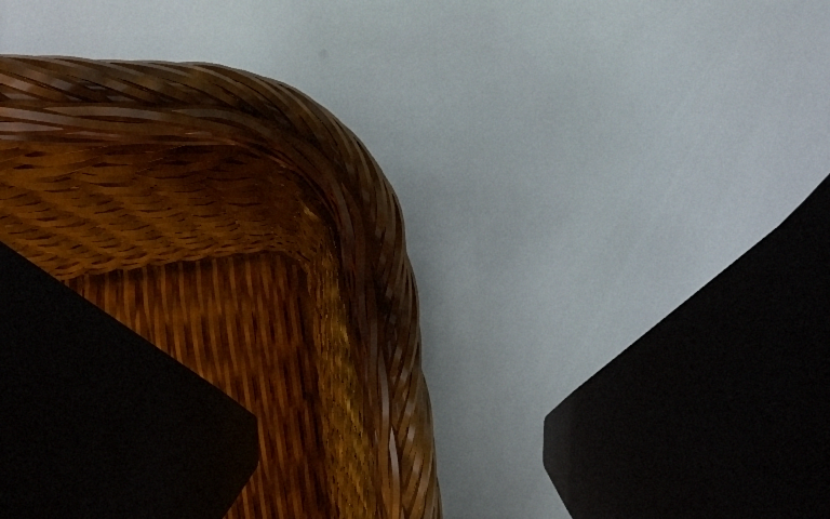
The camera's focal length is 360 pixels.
Question: Distance, please: fingertips to the spot at 705,215.
Answer: about 26.0 centimeters

Question: Distance, please: fingertips to the spot at 313,45.
Answer: about 15.8 centimeters

Question: Distance, please: fingertips to the spot at 818,70.
Answer: about 40.6 centimeters

